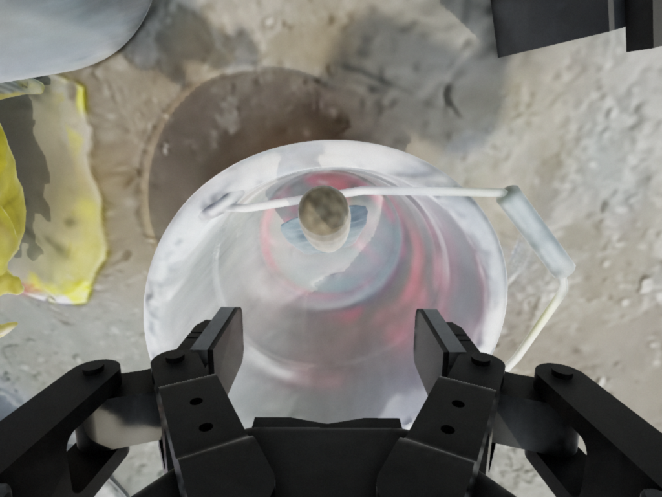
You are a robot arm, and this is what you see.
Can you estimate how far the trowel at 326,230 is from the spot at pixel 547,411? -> Best guess: 14.8 cm.
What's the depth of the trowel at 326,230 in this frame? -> Around 23.0 cm.
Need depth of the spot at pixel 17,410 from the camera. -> I'd say 8.8 cm.
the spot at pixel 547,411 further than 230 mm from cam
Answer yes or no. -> No
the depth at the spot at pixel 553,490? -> 9.8 cm from the camera.
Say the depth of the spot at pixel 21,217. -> 42.1 cm from the camera.
